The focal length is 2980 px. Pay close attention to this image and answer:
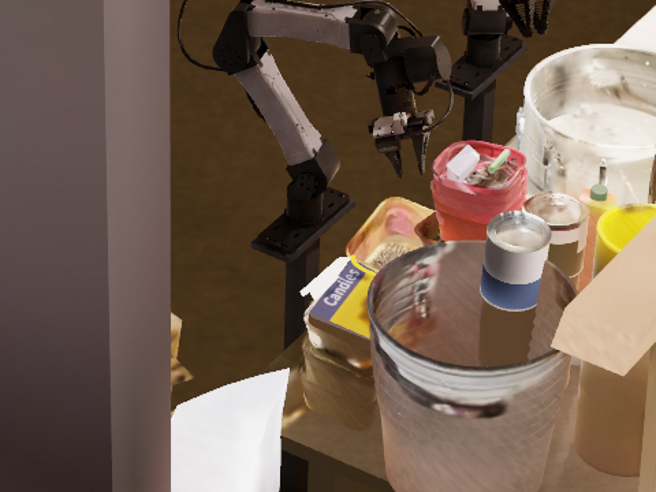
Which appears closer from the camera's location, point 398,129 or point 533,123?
point 398,129

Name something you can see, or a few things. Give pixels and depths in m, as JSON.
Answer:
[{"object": "paint can", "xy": [507, 284], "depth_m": 4.548}]

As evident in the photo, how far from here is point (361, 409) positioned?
4683 millimetres

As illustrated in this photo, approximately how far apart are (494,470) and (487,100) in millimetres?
1297

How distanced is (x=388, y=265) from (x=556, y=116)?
1.02 m

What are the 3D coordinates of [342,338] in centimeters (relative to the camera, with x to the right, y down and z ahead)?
(2.2, 14.4, 465.1)

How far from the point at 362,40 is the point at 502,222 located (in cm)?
47.7

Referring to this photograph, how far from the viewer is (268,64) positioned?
16.444 feet

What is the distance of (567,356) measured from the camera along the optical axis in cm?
444.3

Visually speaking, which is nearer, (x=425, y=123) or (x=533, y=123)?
(x=425, y=123)

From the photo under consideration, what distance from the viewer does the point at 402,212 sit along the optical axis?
4.98 metres

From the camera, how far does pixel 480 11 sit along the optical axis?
17.946 ft

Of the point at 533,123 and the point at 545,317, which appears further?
the point at 533,123

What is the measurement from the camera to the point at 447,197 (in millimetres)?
4651

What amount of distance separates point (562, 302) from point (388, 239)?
1.736 feet

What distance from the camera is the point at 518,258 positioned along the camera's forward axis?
4.51 meters

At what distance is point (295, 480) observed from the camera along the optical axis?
5489 mm

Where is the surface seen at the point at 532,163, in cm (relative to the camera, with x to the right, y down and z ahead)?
(36.2, -14.7, 527.7)
